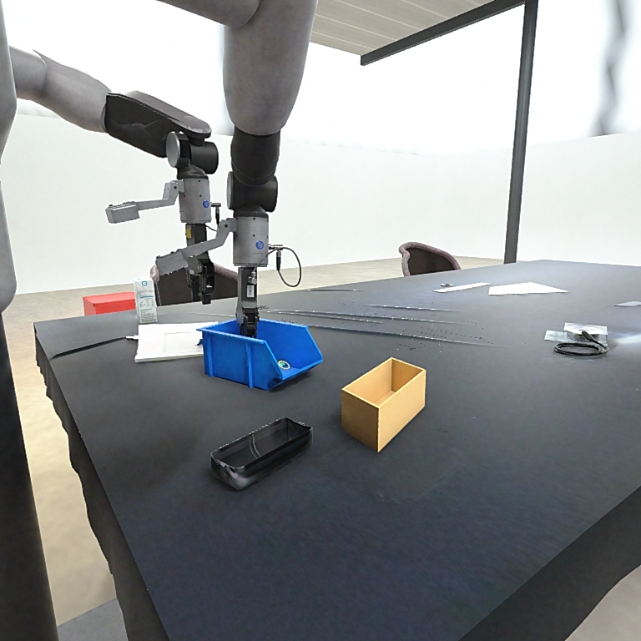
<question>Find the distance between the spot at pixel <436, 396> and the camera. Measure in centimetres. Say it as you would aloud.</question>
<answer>sixty-four centimetres</answer>
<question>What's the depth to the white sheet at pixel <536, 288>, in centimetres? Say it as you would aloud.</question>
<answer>one hundred fifty-two centimetres</answer>
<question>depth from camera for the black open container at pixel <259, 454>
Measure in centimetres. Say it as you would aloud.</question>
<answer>forty-eight centimetres</answer>
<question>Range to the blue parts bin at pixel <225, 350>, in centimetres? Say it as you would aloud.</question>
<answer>seventy centimetres</answer>
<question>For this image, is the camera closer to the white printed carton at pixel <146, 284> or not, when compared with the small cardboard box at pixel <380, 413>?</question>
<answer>nope</answer>
